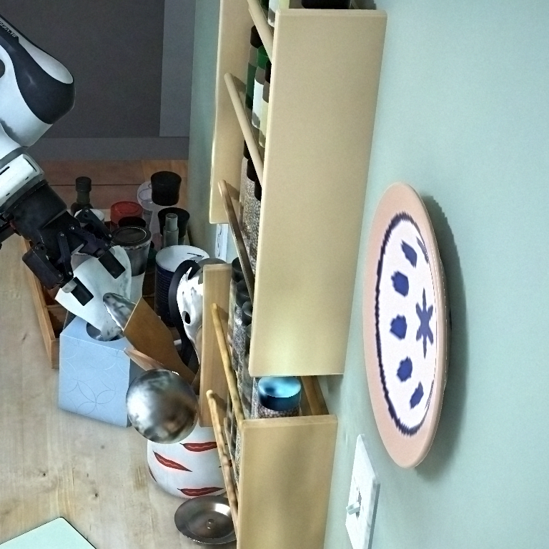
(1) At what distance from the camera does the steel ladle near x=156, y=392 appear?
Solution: 6 feet
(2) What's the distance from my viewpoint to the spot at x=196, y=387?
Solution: 6 feet
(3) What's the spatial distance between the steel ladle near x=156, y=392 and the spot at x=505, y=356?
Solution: 3 feet
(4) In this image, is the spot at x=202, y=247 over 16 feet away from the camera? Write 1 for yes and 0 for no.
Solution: 0
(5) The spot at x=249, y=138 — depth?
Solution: 5 feet
